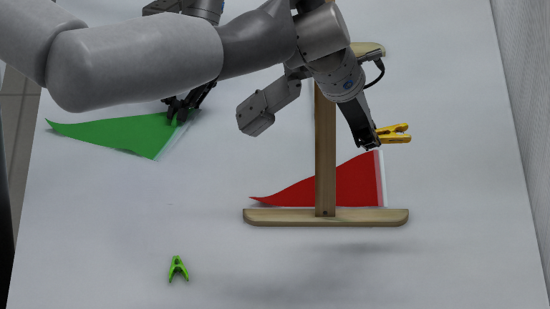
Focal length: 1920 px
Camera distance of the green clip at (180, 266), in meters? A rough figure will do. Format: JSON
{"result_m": 2.5}
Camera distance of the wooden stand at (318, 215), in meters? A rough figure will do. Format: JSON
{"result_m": 2.6}
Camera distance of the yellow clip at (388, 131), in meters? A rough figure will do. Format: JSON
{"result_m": 2.5}
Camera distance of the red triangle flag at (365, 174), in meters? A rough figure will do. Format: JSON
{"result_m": 2.7}
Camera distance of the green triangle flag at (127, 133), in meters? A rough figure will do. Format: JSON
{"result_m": 2.8}
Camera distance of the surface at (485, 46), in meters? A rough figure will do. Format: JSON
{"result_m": 3.0}
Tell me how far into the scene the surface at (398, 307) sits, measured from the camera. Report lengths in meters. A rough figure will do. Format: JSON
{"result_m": 2.5}
